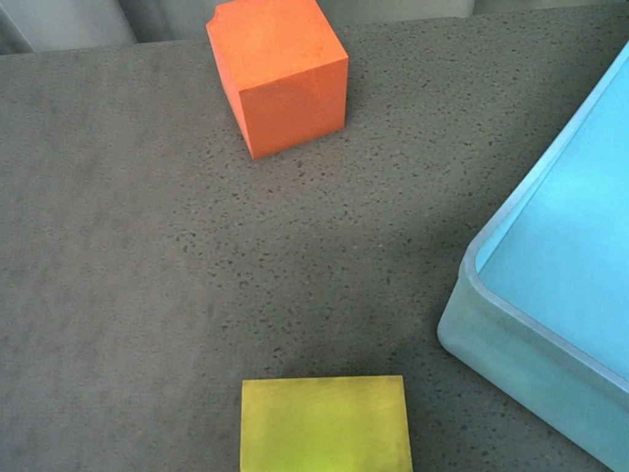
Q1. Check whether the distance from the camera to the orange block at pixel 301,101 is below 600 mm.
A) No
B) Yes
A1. B

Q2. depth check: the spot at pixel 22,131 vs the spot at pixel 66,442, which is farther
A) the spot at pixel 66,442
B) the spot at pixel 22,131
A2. B

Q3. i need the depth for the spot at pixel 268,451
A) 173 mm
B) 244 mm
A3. A

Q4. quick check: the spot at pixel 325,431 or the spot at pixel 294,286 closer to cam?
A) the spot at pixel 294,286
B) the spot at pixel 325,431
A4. B

